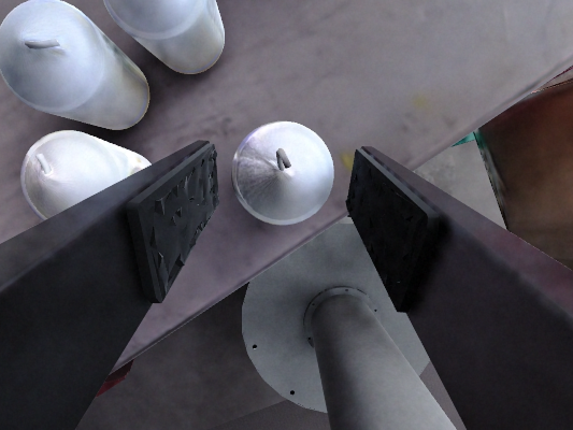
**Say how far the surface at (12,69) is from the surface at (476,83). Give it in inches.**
approximately 7.5 inches

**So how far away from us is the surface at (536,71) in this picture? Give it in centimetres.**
approximately 13.0 centimetres

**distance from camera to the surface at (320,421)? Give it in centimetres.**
approximately 101.2 centimetres

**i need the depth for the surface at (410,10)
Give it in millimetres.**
approximately 126 millimetres

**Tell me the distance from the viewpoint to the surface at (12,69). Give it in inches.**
approximately 3.4 inches

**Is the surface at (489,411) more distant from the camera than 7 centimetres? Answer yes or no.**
no

